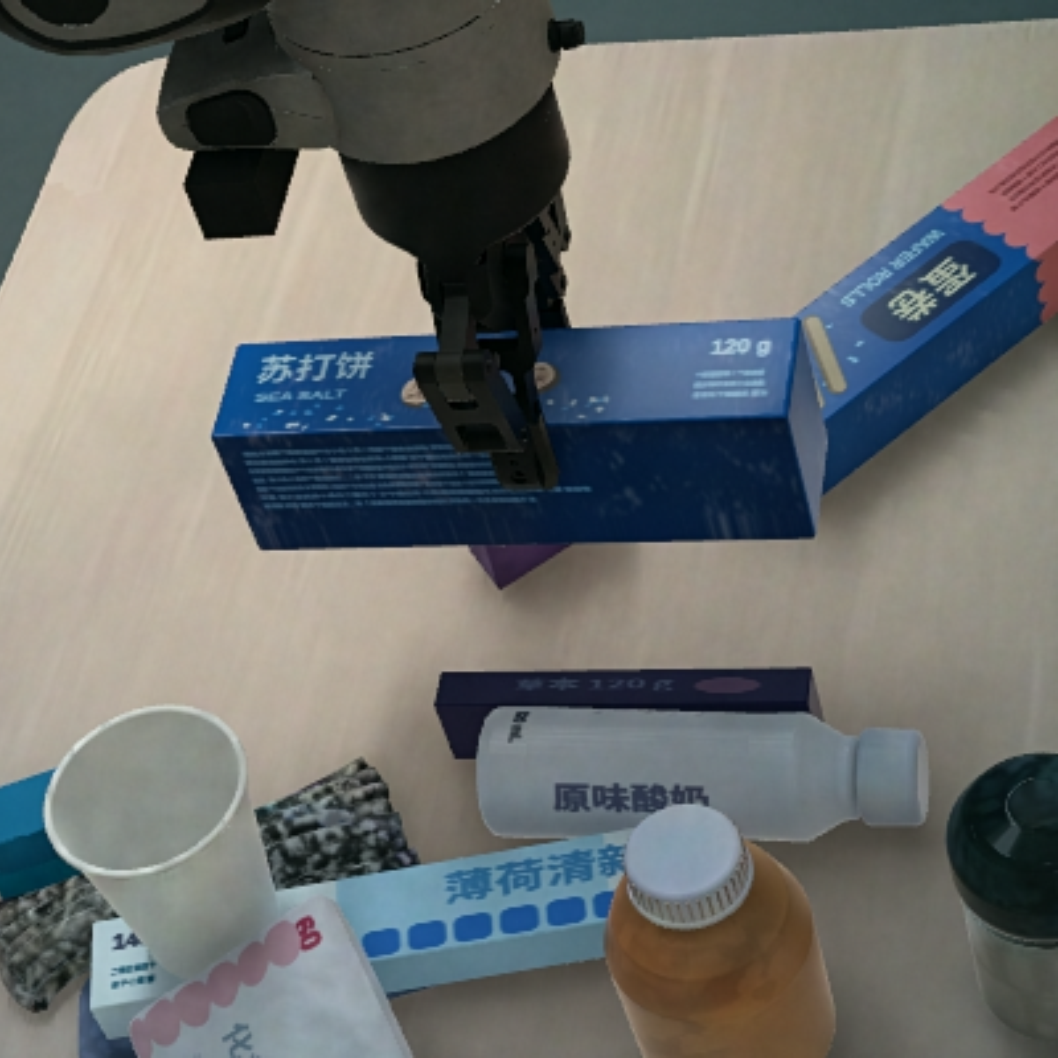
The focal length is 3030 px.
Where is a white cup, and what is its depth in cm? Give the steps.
Location: (204, 858)
Edges: (103, 898), (248, 766)
Apparent span = √((248 − 103)² + (898 − 766)²) = 196 px
Physical span ≈ 7.2 cm
Depth = focal length × physical span ÷ apparent span = 3030 × 7.2 ÷ 196 = 111.3 cm
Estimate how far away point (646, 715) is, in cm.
113.2
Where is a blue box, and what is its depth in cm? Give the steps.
Location: (731, 390)
Edges: (214, 444), (825, 427)
Apparent span = √((825 − 214)² + (444 − 427)²) = 611 px
Physical span ≈ 22.3 cm
Depth = focal length × physical span ÷ apparent span = 3030 × 22.3 ÷ 611 = 110.6 cm
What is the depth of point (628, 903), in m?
1.021
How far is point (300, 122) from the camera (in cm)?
97.8
